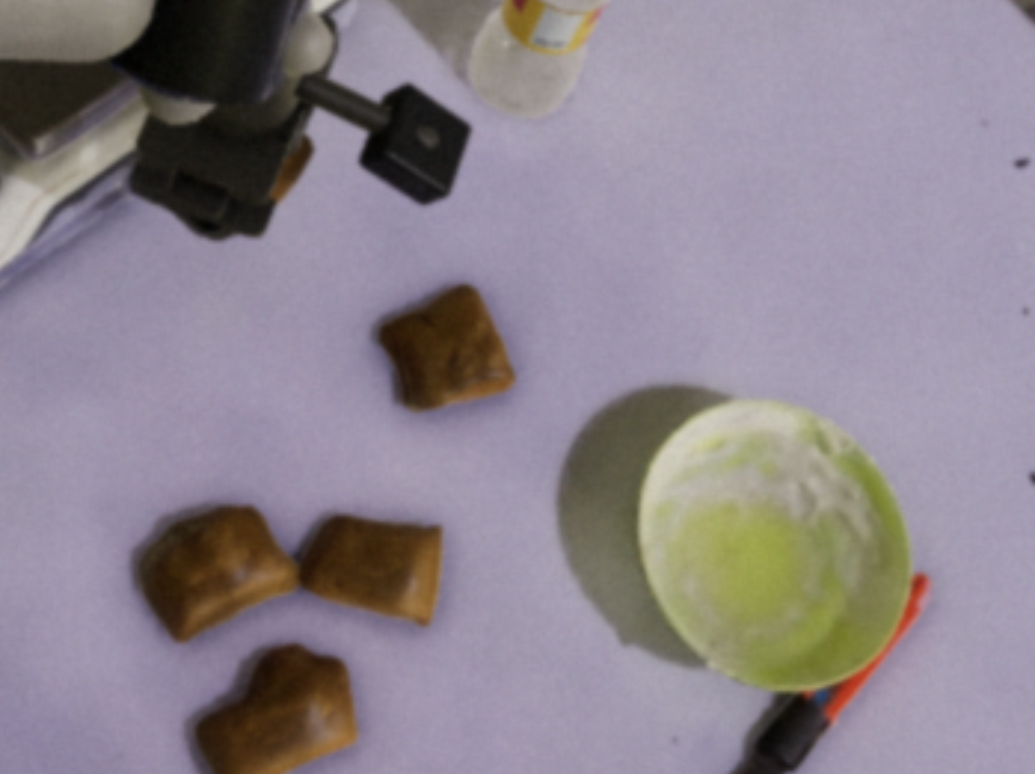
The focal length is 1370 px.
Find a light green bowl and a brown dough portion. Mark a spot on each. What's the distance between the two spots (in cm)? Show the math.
Light green bowl: pixel (805, 544), depth ≈ 80.8 cm
Brown dough portion: pixel (271, 710), depth ≈ 70.7 cm
Difference across the image ≈ 31.0 cm
Depth difference = 80.8 - 70.7 = 10.1 cm
Total distance = √(difference across the image² + depth difference²) = √(31.0² + 10.1²) = 32.6 cm
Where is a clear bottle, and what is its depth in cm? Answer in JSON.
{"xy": [553, 19], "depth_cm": 80.4}
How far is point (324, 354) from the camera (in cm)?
82.0
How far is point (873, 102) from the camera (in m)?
0.965
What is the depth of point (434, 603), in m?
0.753
